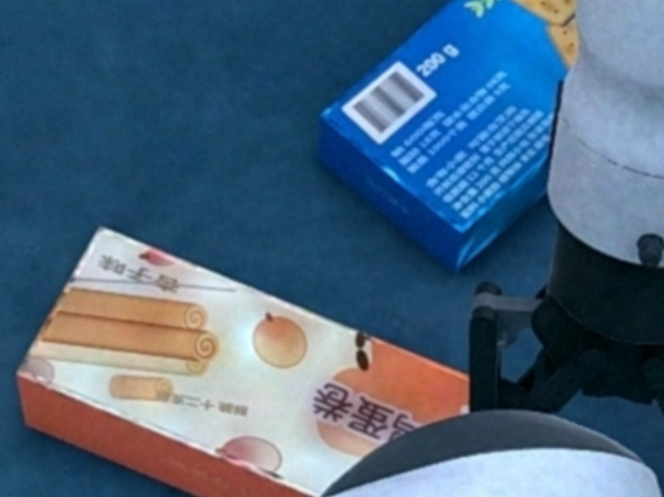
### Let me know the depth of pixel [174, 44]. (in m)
~1.50 meters

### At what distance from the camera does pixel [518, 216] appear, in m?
~1.45 meters

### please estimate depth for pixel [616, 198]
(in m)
~1.13 meters

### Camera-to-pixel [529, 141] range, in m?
~1.42 meters

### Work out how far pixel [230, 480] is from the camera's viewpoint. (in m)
~1.34 meters

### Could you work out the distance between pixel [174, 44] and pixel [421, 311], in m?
~0.20 meters

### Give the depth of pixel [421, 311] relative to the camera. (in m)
~1.43 meters

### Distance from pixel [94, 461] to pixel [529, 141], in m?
~0.27 meters

